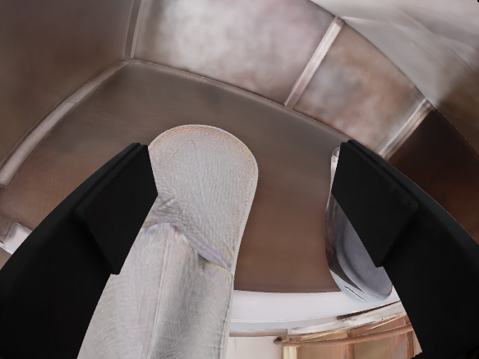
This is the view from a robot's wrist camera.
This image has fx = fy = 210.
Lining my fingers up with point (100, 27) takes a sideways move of 8 inches to the left.
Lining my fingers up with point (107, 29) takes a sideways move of 8 inches to the left.
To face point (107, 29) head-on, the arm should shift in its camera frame up.
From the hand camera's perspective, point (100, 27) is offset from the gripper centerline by 5 inches up.
